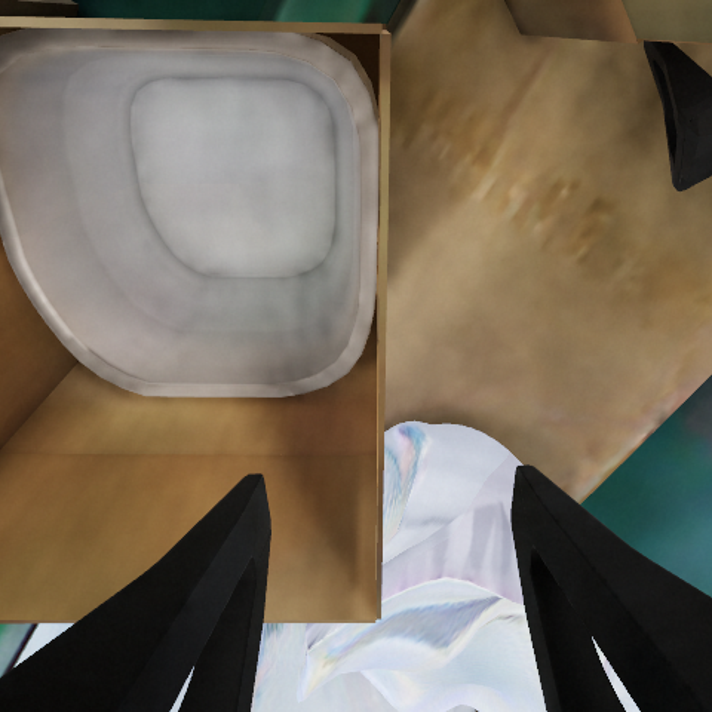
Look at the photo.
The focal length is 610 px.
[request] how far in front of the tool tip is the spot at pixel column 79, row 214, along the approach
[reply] Still 23.8cm.
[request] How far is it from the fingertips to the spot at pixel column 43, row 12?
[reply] Close to 34.9cm.
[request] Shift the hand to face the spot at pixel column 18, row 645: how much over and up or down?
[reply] 15.5cm to the left and 15.7cm down to line up with the spot at pixel column 18, row 645.
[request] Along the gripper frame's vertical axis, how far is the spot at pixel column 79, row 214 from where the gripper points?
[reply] The up/down move of the end effector in its own frame that lines it up with the spot at pixel column 79, row 214 is 2.3cm down.
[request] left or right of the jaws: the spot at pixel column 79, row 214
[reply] From what I can see, left.
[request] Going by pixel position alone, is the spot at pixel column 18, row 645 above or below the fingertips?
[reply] The spot at pixel column 18, row 645 appears below the fingertips in the shot.
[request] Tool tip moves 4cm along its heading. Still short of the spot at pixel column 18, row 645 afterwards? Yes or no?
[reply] Yes
